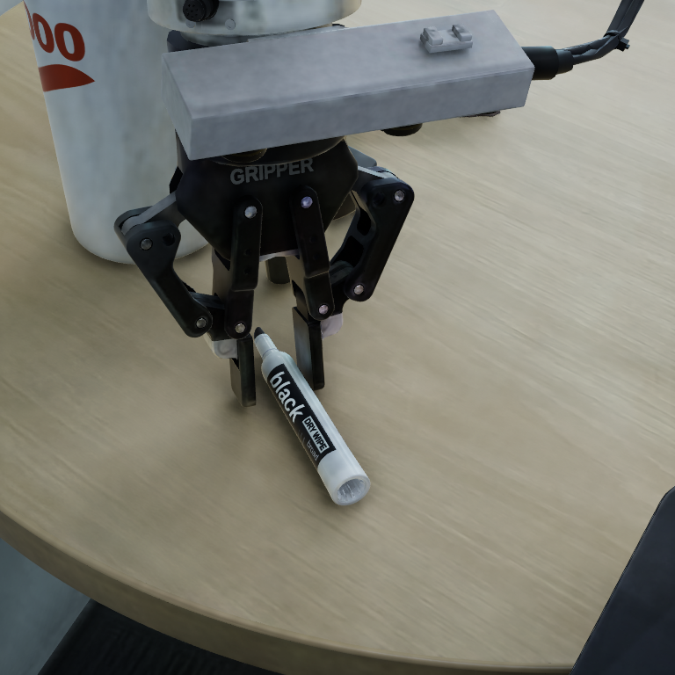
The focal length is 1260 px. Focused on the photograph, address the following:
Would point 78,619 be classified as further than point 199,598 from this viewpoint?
Yes

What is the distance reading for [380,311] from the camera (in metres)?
0.656

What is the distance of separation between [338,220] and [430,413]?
16.2cm

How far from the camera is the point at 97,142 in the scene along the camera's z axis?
63.8 centimetres

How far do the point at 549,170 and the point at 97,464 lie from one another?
327mm

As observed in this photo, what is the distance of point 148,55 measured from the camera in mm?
609

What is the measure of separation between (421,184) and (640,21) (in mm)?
248

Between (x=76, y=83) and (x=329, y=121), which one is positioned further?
(x=76, y=83)

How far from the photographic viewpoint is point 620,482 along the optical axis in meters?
0.563

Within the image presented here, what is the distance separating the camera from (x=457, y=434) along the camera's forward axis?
588 millimetres

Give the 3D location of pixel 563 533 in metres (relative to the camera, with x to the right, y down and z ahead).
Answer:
(0.097, 0.084, 0.542)

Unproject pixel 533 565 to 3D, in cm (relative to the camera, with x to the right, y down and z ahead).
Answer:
(8.2, 9.6, 53.0)

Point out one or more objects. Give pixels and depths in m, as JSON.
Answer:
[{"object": "white marker", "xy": [308, 416], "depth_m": 0.576}]

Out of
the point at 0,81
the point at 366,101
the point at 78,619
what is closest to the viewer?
the point at 366,101

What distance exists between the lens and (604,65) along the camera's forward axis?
2.738 feet

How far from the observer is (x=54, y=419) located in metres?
0.604

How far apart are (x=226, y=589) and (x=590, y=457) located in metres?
0.176

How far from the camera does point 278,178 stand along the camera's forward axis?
0.548 m
